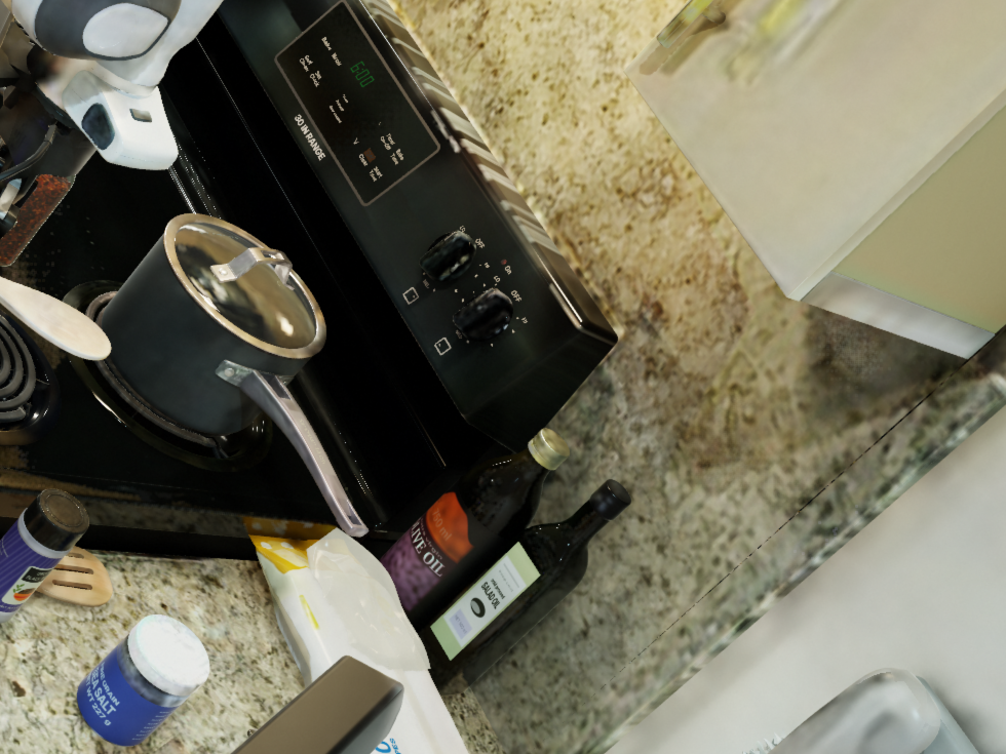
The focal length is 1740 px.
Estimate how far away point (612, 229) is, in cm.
167.1
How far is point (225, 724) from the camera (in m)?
1.414
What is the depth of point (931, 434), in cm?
143.2
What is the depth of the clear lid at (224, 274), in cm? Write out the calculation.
True span: about 17.6 cm
Endpoints: (164, 240), (326, 331)
Span in the image = sqrt((326 - 164)^2 + (331 - 240)^2) = 186 px
Depth = focal length * true span / span in the image = 1740 * 17.6 / 186 = 164.6 cm
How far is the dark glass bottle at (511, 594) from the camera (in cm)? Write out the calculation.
True span: about 7.7 cm
Endpoints: (484, 564), (538, 622)
Span in the image = sqrt((538 - 484)^2 + (622 - 564)^2) = 79 px
Depth = focal length * true span / span in the image = 1740 * 7.7 / 79 = 169.6 cm
